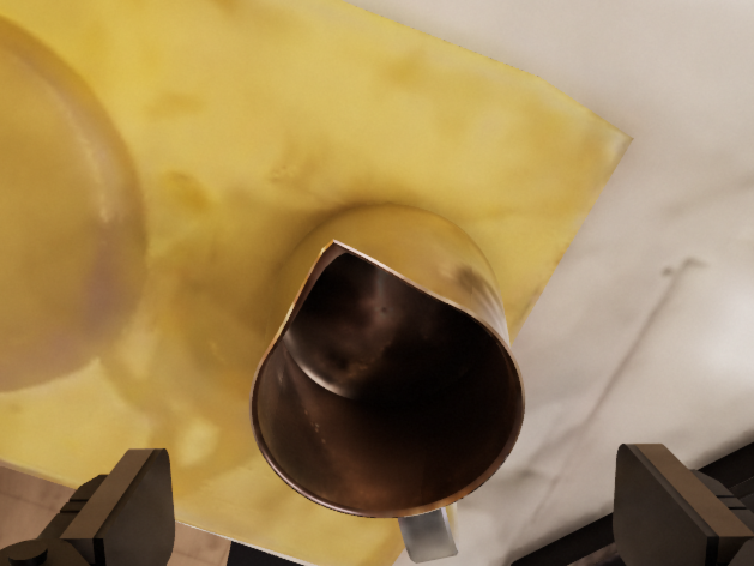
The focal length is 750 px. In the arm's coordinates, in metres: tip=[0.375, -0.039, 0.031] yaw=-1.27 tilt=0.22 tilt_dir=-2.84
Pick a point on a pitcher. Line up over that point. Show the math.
Pitcher: at (359, 317)
Spot straight below the gripper: (376, 275)
Error right in the picture ≈ -0.006 m
Error up in the picture ≈ -0.015 m
Picture right, in the arm's axes = (cos(yaw), sin(yaw)) = (cos(-1.27), sin(-1.27)) = (0.296, -0.955)
Picture up, in the arm's axes = (-sin(yaw), cos(yaw)) = (0.955, 0.296)
Move = error right × picture right + error up × picture up = -0.006 × (0.296, -0.955) + (-0.015) × (0.955, 0.296) = (-0.016, 0.001) m
Target = tip + move = (0.375, -0.039) + (-0.016, 0.001) = (0.359, -0.038) m
Length of the move = √((-0.016)² + 0.001²) = 0.016 m
Lined up before the move (within 0.02 m)? 0.016 < 0.02, so yes
